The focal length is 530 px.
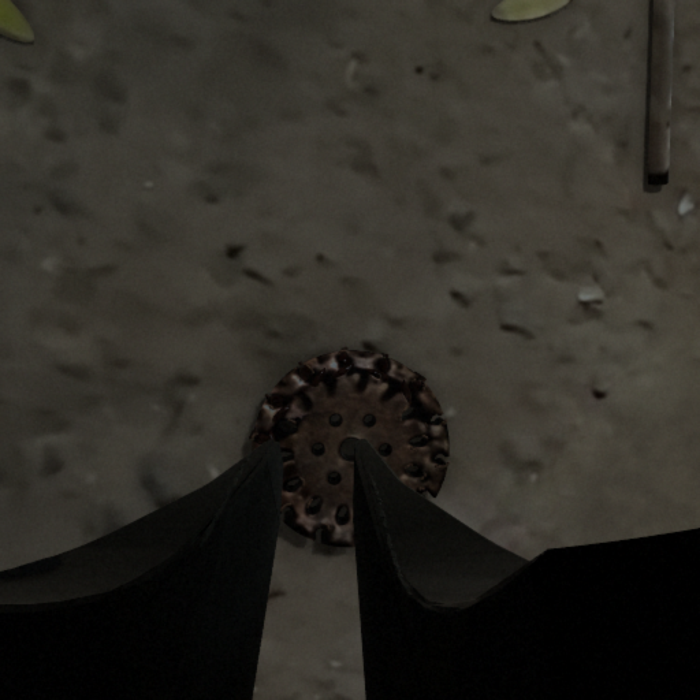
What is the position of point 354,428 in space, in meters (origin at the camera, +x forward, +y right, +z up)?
(0.315, 0.003, -0.047)

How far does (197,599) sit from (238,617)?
0.024 m

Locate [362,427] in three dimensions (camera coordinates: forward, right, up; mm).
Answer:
(315, 8, -46)

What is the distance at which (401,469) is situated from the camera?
318 mm

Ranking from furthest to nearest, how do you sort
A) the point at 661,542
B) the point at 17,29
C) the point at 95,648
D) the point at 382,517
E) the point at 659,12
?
the point at 659,12 → the point at 17,29 → the point at 382,517 → the point at 95,648 → the point at 661,542

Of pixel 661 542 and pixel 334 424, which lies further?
pixel 334 424

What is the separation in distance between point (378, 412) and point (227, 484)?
234 mm

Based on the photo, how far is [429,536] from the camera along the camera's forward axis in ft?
0.204

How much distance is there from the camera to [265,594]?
0.348ft

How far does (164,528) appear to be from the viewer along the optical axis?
0.217 ft

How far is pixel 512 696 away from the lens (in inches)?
0.70

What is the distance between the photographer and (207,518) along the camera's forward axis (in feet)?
0.228

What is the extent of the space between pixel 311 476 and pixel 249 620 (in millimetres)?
224

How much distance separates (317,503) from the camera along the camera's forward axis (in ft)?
1.077

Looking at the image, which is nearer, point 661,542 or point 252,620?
point 661,542

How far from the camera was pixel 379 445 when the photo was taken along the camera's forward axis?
31.6 cm

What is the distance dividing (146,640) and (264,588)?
0.194ft
